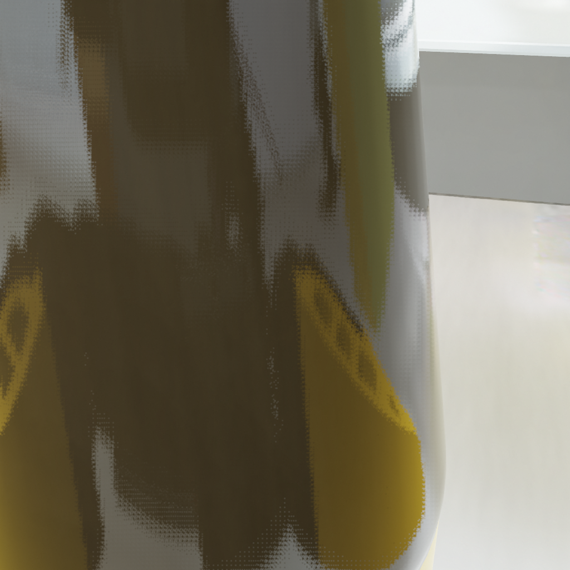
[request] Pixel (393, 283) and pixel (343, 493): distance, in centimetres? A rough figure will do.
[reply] 2
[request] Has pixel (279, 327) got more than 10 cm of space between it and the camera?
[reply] no
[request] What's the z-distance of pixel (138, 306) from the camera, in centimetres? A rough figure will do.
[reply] 5
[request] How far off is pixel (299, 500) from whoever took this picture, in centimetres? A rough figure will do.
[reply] 6
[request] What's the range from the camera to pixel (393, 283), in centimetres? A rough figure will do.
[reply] 6
